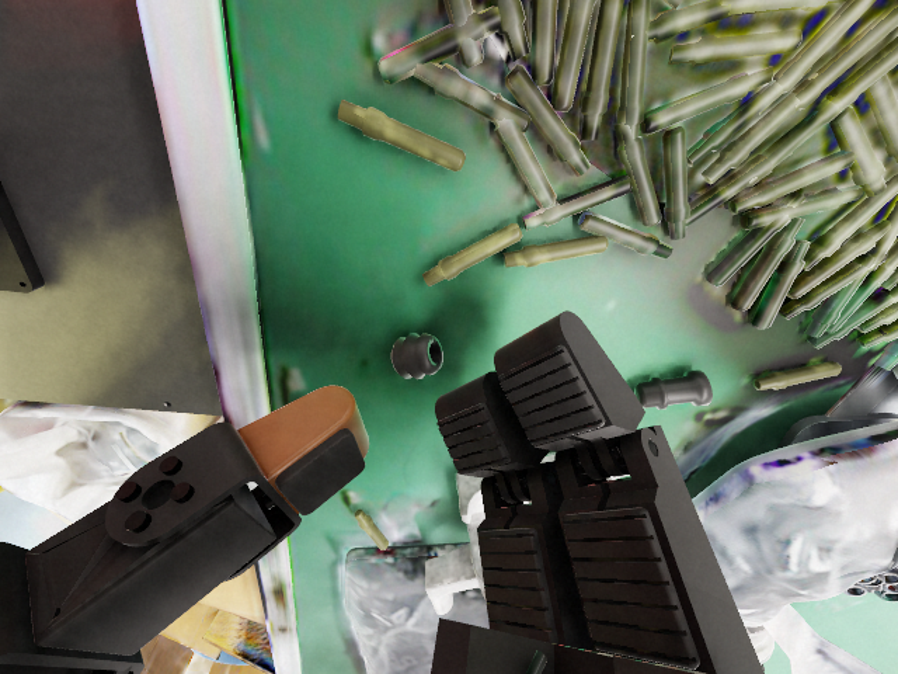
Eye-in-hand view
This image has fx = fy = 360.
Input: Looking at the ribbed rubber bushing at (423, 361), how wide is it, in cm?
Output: ~1.8cm
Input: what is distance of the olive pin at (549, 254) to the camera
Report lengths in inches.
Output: ~4.3in
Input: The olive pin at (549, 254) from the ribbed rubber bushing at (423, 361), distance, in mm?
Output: ~52mm
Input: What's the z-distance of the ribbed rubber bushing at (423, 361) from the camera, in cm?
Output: ~11.7cm
